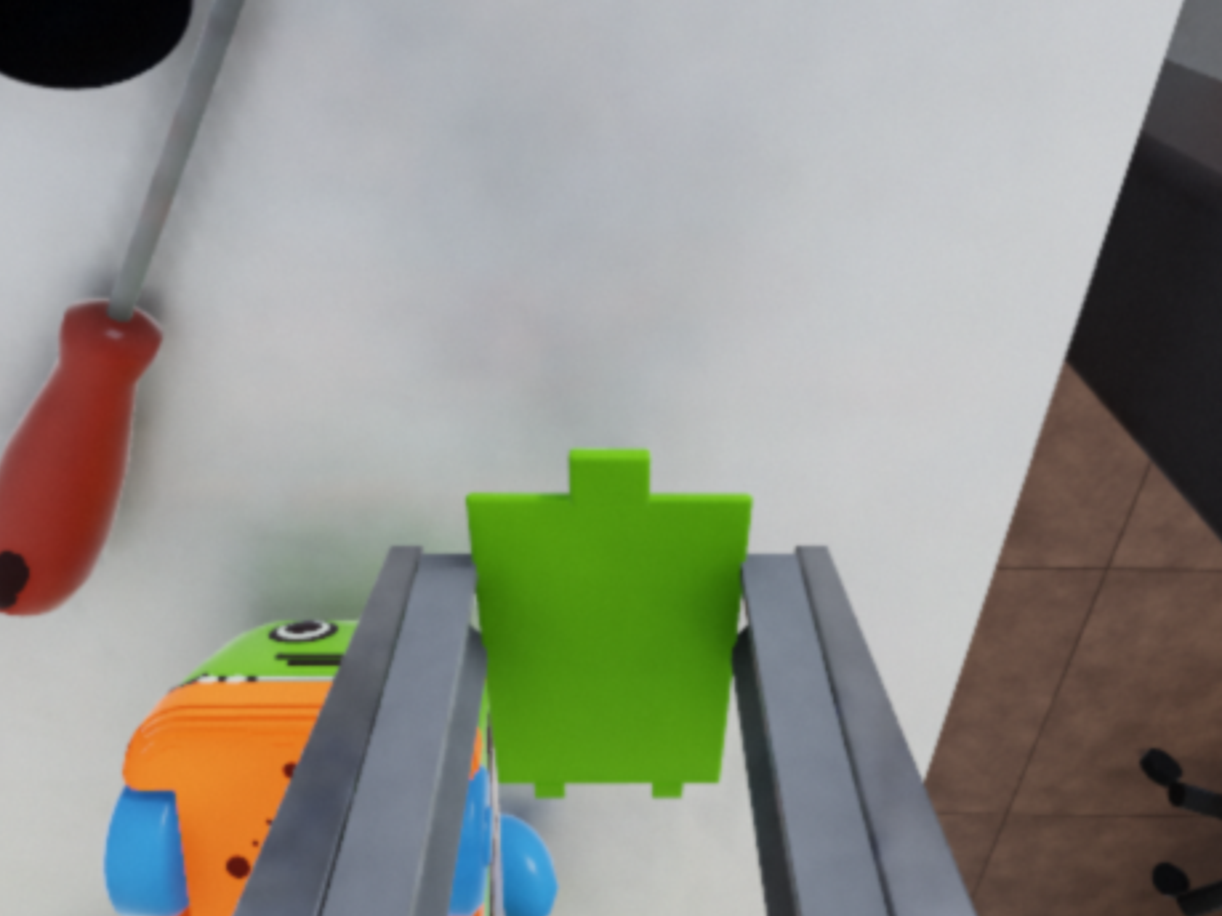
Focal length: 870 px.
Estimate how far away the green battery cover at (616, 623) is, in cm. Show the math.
Actual size: about 3.6 cm
Endpoints: (479, 623), (737, 623)
Size in pixels = 737 - 479 = 258 px
Depth = focal length * actual size / size in pixels = 870 * 3.6 / 258 = 12.1 cm
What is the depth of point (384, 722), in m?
0.093
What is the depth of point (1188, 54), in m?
0.838
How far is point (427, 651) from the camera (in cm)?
10.1
